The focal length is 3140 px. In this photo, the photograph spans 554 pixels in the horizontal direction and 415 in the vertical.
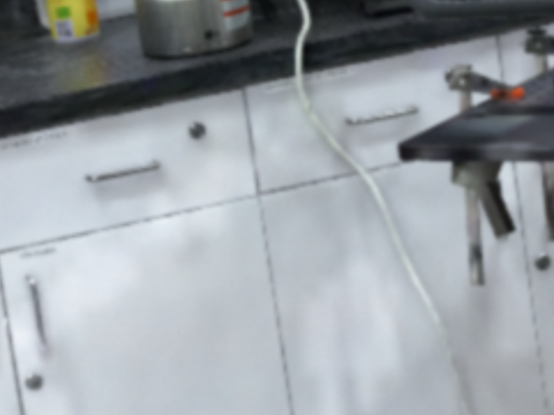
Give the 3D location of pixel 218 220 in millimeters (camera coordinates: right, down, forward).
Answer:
(-84, 18, 4476)

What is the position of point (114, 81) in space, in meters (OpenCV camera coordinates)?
(-0.228, -0.176, 4.385)

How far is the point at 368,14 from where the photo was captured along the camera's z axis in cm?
455.7

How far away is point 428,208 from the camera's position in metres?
4.584

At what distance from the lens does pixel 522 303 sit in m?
4.663

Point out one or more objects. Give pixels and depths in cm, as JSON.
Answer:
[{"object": "silver coffee pot", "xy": [181, 10], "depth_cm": 445.6}, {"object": "door", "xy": [181, 337], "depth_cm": 448.8}]

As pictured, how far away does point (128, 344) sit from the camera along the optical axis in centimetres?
446.2

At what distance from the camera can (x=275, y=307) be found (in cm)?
453.6

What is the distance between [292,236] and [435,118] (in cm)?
27.3

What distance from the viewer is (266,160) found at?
4484 mm

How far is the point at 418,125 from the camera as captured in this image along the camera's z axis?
14.944 ft

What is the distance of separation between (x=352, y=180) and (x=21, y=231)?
19.51 inches

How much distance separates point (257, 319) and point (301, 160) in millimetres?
239

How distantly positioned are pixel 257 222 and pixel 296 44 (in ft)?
0.856

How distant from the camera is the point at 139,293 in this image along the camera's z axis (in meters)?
4.455
